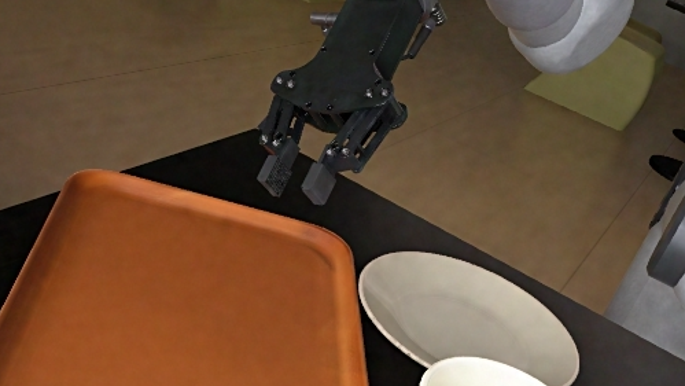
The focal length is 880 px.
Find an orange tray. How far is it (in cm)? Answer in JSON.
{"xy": [269, 308], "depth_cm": 61.5}
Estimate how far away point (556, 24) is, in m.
0.83
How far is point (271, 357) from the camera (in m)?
0.57
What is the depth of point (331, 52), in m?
0.55
